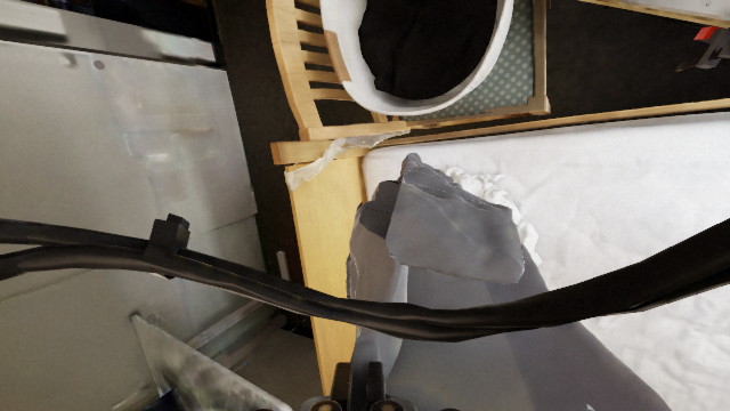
Of point (361, 16) and point (594, 312), the one nearer the lens is point (594, 312).
Of point (359, 315) and point (508, 215), the one nearer the lens is point (359, 315).
Of point (424, 79) and point (554, 218), the one nearer the lens is point (424, 79).
Along the camera's viewing axis, point (445, 49) is 66.8cm out.
distance from point (445, 49) to point (359, 315) is roughly 73.1cm
As the crow flies, point (361, 16) to point (594, 312) is 87.8cm.
